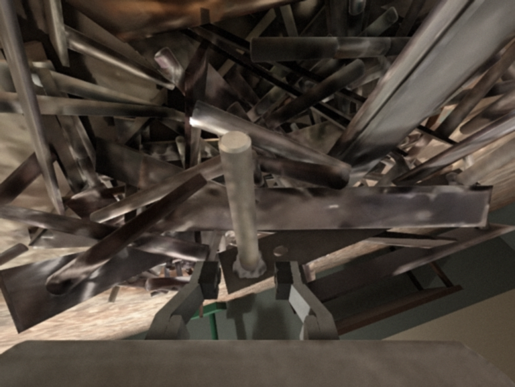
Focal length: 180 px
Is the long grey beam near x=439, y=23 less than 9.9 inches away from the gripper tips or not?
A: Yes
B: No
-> A
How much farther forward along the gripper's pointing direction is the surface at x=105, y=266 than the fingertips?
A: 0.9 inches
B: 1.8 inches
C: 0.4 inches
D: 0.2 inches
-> B
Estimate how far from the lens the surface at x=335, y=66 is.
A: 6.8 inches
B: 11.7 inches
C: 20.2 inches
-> A
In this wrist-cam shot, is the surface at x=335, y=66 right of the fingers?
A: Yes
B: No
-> A
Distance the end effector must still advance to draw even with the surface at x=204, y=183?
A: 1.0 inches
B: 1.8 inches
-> B
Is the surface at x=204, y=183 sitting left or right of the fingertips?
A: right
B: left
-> B
